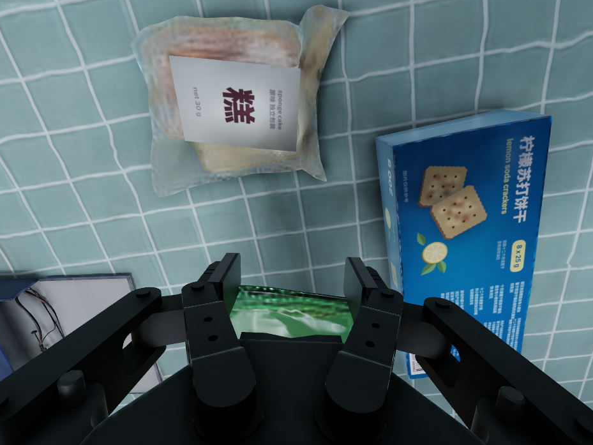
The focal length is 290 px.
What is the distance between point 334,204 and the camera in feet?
0.802

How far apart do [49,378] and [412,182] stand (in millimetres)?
189

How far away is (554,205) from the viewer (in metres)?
0.245

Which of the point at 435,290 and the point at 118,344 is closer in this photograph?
the point at 118,344

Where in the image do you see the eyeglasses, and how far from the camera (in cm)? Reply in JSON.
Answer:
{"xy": [44, 320], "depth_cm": 27.3}

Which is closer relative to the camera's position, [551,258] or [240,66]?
[240,66]

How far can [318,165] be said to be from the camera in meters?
0.217

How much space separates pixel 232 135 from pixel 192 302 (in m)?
0.103

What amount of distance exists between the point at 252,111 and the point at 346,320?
0.128 meters

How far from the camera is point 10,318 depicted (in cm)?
28.3

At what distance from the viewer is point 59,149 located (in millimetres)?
223

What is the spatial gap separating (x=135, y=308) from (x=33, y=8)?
23.0 centimetres

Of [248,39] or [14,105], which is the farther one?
[14,105]

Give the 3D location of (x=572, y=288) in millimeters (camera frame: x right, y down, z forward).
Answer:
(262, 63, 277)

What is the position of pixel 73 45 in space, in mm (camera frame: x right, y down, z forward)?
(-156, -123, 196)

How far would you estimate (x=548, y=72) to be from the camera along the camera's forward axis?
0.207 m

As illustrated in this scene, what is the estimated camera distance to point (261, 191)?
0.780 ft

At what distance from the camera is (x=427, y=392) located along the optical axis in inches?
13.15
